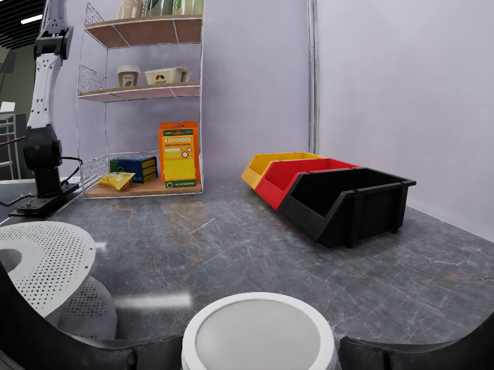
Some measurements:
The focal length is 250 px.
Is the red bin at (267, 186) less than 0.16 m away from the gripper tips or not?
a: Yes b: No

b

Is the black bin at (352, 205) less than 0.36 m away from the gripper tips or not?
a: Yes b: No

a

Is the point at (397, 190) less than 0.13 m away from the gripper tips or not?
a: Yes b: No

b

Is the point at (219, 227) less than 0.4 m away from the gripper tips or not?
a: Yes b: No

a

Is the point at (119, 211) less than 0.74 m away from the gripper tips or not?
a: No b: Yes

b

